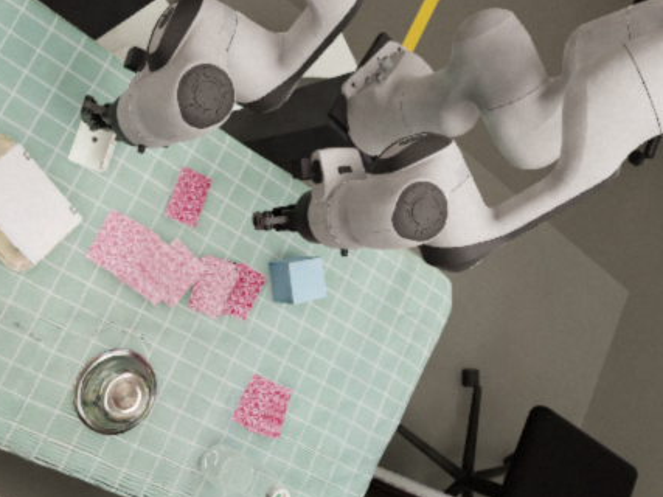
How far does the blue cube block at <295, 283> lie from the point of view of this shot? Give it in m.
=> 1.32 metres
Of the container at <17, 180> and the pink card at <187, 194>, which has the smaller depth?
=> the container
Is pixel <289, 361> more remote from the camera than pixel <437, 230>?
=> yes
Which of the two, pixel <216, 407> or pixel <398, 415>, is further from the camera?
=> pixel <398, 415>
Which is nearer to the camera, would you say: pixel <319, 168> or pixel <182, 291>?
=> pixel <319, 168>
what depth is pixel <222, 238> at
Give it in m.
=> 1.32 metres
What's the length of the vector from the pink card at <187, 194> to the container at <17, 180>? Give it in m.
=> 0.29 metres
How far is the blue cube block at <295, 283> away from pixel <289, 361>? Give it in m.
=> 0.16 metres
